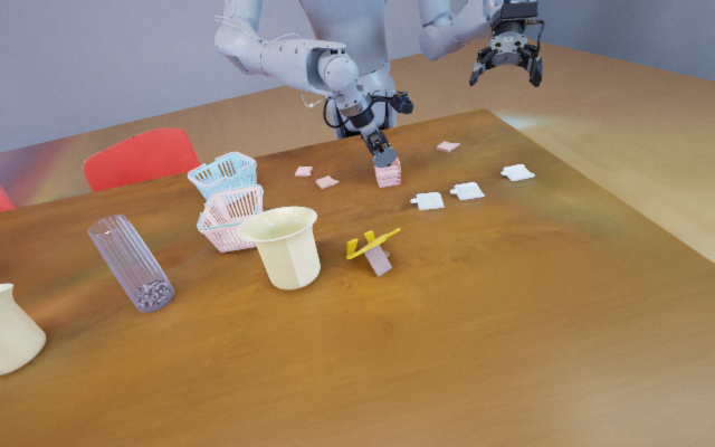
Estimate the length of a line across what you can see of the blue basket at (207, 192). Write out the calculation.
Physical size ≈ 16.7 cm
Opposite edges: (194, 183), (256, 163)
Size in pixels = √((256 - 194)² + (183 - 163)²) = 65 px
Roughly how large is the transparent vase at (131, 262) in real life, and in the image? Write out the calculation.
Physical size ≈ 20.2 cm
Opposite edges: (102, 218), (162, 308)
Size in pixels = √((162 - 102)² + (308 - 218)²) = 108 px
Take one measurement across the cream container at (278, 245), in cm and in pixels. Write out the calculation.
Physical size ≈ 16.3 cm
Opposite edges: (276, 209), (281, 289)
Size in pixels = √((281 - 276)² + (289 - 209)²) = 80 px
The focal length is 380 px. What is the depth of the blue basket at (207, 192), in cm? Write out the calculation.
Distance = focal length · physical size / size in pixels = 380 · 16.7 / 65 = 97.6 cm
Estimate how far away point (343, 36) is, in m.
1.117
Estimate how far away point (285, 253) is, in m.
0.688
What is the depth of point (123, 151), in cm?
137.1
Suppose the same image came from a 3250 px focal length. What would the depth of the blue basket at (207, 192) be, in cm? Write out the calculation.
Distance = focal length · physical size / size in pixels = 3250 · 16.7 / 65 = 835.0 cm
